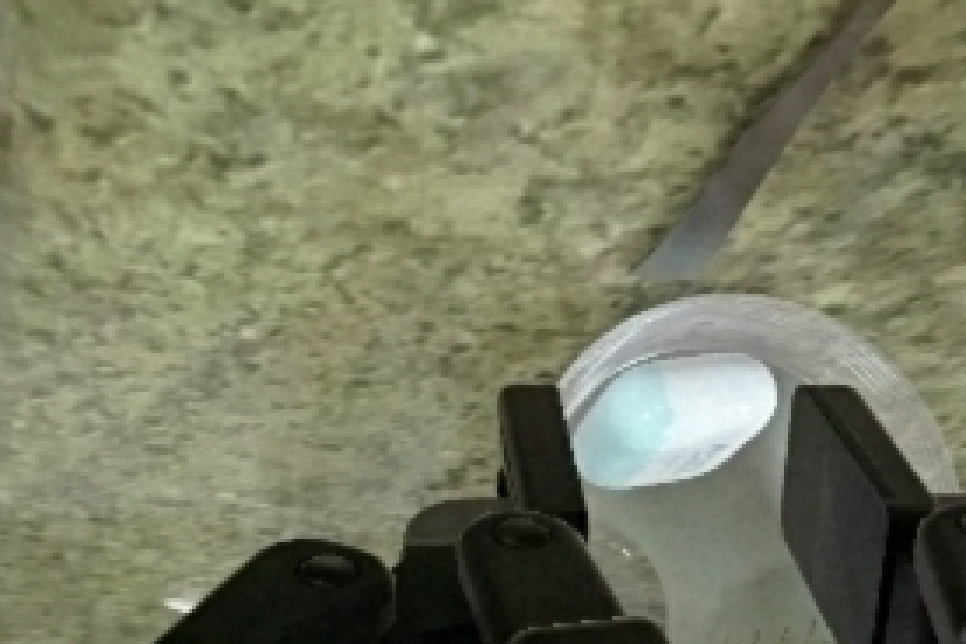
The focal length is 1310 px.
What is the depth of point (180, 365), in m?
0.344
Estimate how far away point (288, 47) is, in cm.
22.1
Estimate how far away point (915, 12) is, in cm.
21.8
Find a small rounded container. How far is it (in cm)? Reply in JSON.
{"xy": [691, 425], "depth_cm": 31.8}
